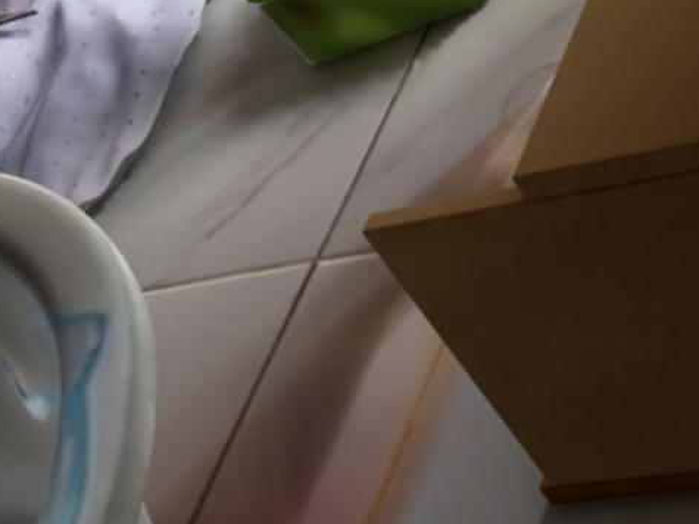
The spot at (66,361) and the open brown box at (693,283) sit about 22.4 centimeters from each other.
Comparing the spot at (459,115) with the open brown box at (693,283), the nearer to the camera is the open brown box at (693,283).
From the lens, the spot at (162,118) is about 133.5 centimeters away.
As the crow flies, the spot at (162,118) to the spot at (236,504) is 33.8 centimeters.
Measured from the camera, the spot at (236,504) is 105.3 centimeters away.
The spot at (66,361) sits 88.4 centimeters from the camera.
The spot at (58,112) and the spot at (58,479) differ in depth, and the closer of them is the spot at (58,479).
A string stretched from the spot at (58,479) to the spot at (396,134) would measure 40.3 centimeters.
